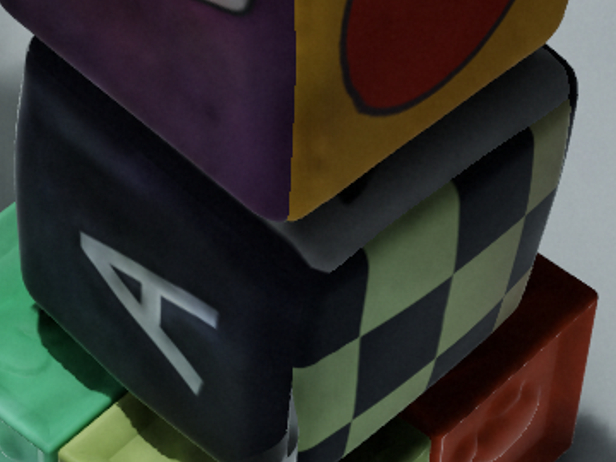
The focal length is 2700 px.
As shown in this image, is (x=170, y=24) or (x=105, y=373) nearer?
(x=170, y=24)

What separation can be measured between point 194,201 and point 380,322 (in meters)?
0.042

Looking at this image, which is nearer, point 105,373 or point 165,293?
point 165,293

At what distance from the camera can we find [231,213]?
48.3 cm

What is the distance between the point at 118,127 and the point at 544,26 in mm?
80

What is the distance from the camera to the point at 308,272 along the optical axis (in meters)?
0.477

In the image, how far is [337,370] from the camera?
1.641 ft

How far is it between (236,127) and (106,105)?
51 mm

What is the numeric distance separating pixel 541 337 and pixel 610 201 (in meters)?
0.108

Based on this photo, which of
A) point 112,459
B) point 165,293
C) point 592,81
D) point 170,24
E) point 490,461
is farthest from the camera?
point 592,81

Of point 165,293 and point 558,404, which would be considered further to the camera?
point 558,404

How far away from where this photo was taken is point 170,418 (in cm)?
52.9

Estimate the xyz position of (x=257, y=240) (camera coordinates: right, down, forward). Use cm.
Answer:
(-0.9, 0.2, 48.0)

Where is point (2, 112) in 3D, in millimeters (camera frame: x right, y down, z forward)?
(-76, -30, 673)

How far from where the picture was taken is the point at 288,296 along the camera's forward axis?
0.479 meters

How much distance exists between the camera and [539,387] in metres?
0.582

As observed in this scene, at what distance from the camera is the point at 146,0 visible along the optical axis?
45.3cm

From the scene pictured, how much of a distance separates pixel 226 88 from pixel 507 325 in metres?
0.134

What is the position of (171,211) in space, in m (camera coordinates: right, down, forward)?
(-0.025, -0.004, 0.492)

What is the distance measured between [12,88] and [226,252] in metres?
0.208

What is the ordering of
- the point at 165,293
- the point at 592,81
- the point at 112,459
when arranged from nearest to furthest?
the point at 165,293 → the point at 112,459 → the point at 592,81

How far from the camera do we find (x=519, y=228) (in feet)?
1.712

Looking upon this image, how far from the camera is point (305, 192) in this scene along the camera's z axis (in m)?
0.462
